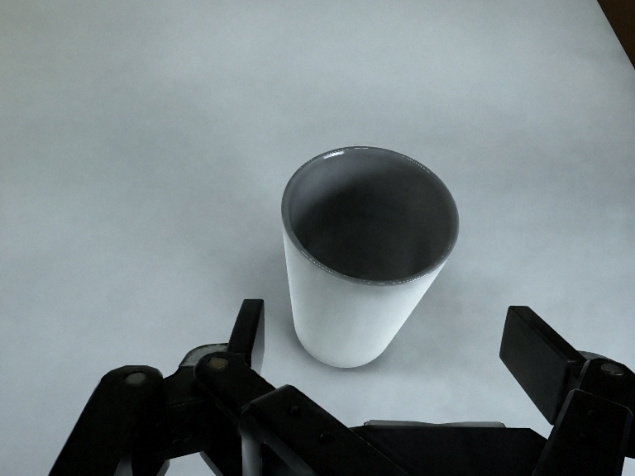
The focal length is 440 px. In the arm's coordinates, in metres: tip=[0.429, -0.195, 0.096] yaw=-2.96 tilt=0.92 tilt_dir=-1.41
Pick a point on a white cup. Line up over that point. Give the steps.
White cup: at (355, 211)
Spot straight below the gripper: (342, 404)
Error right in the image: about 0.003 m
Error up in the image: about 0.091 m
Image right, in the arm's axes = (cos(yaw), sin(yaw)) = (cos(-2.96), sin(-2.96)) = (-0.984, -0.181)
Image up, in the arm's axes = (-sin(yaw), cos(yaw)) = (0.181, -0.984)
Move = error right * image right + error up * image up = 0.003 * (-0.984, -0.181) + 0.091 * (0.181, -0.984) = (0.014, -0.090) m
New position = tip + move = (0.429, -0.195) + (0.014, -0.090) = (0.443, -0.285) m
Distance to move = sqrt(0.014^2 + (-0.090)^2) = 0.091 m
Lined up already (within 0.02 m)? 0.091 >= 0.02, so no
